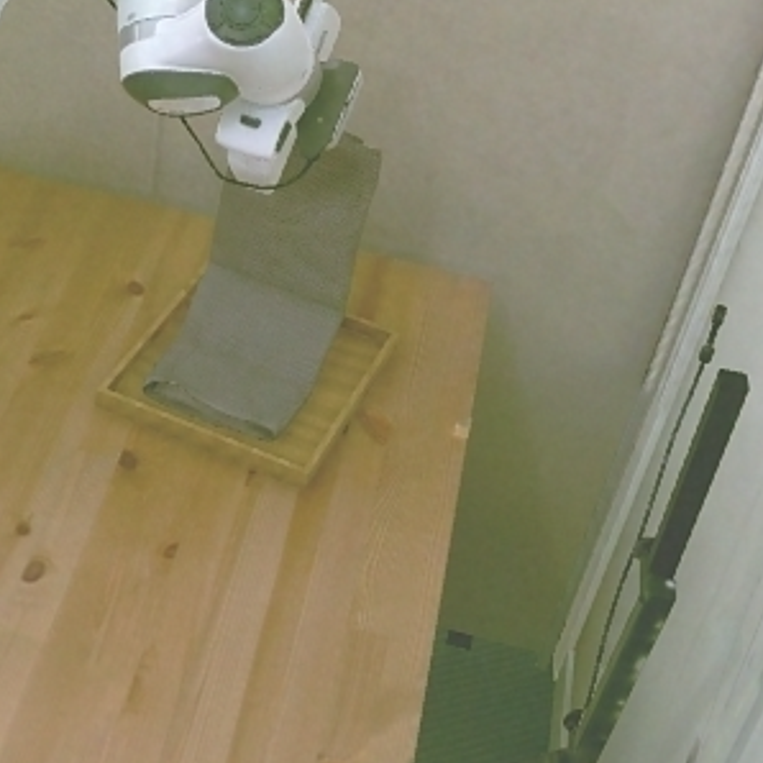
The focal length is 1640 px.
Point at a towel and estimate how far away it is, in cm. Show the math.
Location: (275, 272)
Edges: (210, 251), (345, 305)
Apparent size = √((345 − 210)² + (305 − 251)²) = 145 px
Physical size ≈ 17.4 cm
Distance = focal length × physical size ÷ apparent size = 1640 × 17.4 ÷ 145 = 196.8 cm
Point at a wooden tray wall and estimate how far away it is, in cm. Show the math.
Location: (134, 408)
Edges: (102, 398), (308, 481)
Apparent size = √((308 − 102)² + (481 − 398)²) = 222 px
Physical size ≈ 25.2 cm
Distance = focal length × physical size ÷ apparent size = 1640 × 25.2 ÷ 222 = 186.2 cm
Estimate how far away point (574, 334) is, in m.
2.213
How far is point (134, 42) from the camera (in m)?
1.538
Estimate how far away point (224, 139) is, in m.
1.634
